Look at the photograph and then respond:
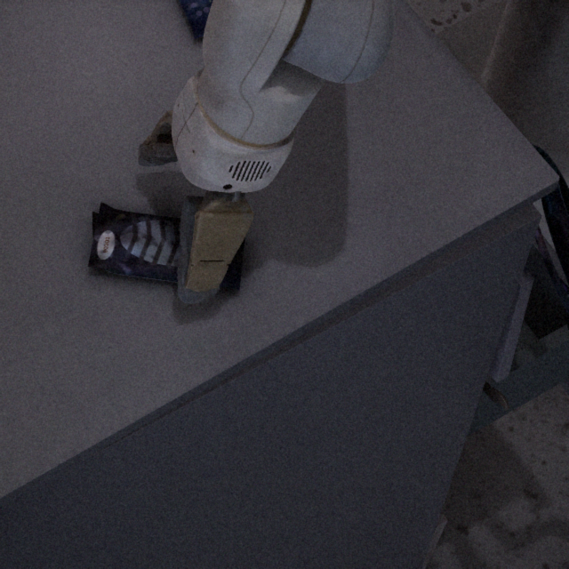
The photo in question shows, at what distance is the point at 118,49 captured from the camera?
1.807 m

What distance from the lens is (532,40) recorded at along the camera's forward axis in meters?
2.311

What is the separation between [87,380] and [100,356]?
23 mm

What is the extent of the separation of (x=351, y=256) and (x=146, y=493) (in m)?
0.260

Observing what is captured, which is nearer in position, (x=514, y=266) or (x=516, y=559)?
(x=514, y=266)

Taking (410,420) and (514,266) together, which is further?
(410,420)

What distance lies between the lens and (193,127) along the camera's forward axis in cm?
155.5

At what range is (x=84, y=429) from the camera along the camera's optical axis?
63.63 inches

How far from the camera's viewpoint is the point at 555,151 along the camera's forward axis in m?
2.435

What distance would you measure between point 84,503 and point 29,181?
0.267 m

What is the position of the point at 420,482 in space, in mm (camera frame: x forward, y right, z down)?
(2149, 139, 201)

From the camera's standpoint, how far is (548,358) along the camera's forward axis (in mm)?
2182

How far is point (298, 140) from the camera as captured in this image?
5.817 ft

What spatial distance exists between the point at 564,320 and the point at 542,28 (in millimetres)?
323

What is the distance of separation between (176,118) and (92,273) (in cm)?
17.5

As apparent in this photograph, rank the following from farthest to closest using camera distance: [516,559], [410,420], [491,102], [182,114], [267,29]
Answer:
1. [516,559]
2. [410,420]
3. [491,102]
4. [182,114]
5. [267,29]

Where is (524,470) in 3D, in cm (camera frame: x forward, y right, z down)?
(259.2, 29.4, 22.9)

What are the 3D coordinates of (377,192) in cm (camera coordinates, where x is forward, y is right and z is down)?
(175.3, 7.7, -7.6)

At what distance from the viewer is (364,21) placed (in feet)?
4.771

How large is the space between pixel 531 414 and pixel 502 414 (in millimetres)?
401

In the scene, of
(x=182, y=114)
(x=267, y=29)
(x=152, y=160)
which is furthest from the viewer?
(x=152, y=160)

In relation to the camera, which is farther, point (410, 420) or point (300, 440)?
point (410, 420)

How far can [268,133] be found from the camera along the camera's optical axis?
60.43 inches
